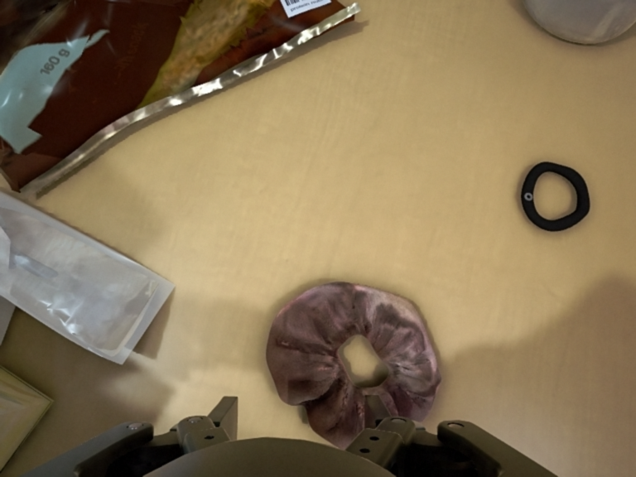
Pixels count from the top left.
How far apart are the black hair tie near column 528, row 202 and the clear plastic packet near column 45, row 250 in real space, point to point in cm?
32.7 centimetres

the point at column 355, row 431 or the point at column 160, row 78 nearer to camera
The point at column 355, row 431

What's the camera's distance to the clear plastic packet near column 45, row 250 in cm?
24.0 centimetres

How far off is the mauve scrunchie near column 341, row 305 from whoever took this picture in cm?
24.3 centimetres

